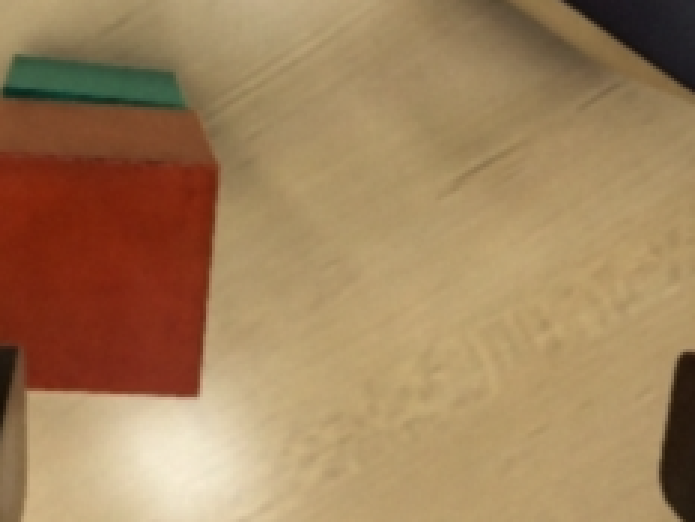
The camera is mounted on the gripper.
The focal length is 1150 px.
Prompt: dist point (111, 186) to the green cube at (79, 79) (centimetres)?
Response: 7.0 cm

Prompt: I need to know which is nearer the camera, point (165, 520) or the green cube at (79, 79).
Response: the green cube at (79, 79)

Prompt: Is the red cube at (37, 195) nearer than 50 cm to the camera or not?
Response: yes

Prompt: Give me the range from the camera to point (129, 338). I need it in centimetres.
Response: 23.0 cm

